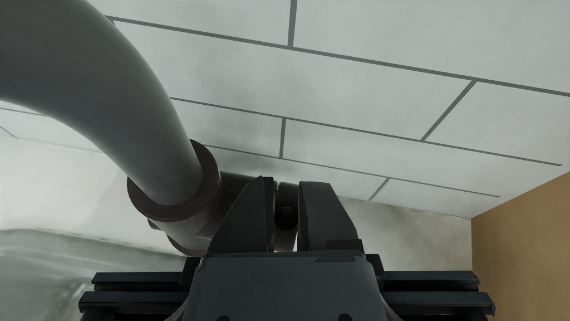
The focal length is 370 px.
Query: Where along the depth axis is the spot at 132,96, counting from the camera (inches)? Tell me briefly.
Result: It's roughly 3 in from the lens.
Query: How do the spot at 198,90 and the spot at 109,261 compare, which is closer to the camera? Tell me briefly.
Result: The spot at 198,90 is nearer the lens.
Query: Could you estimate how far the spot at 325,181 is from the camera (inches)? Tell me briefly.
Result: It's 7 in away.
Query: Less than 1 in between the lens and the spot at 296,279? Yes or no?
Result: No
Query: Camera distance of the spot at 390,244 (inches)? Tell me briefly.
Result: The camera is 8 in from the spot at 390,244.
